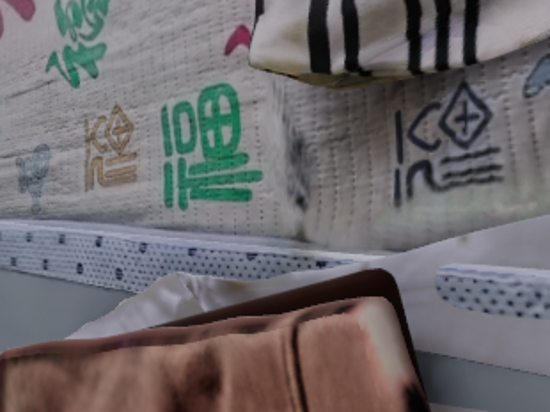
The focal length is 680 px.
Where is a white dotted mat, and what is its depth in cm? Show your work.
Location: (128, 256)
Edge pixels: (126, 290), (131, 234)
Apparent size = sqrt((131 - 126)^2 + (290 - 234)^2) = 56 px
True size ≈ 4.3 cm
Depth = focal length * true size / apparent size = 680 * 4.3 / 56 = 52.2 cm
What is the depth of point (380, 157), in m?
0.377
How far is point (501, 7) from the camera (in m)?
0.327
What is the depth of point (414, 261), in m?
0.348
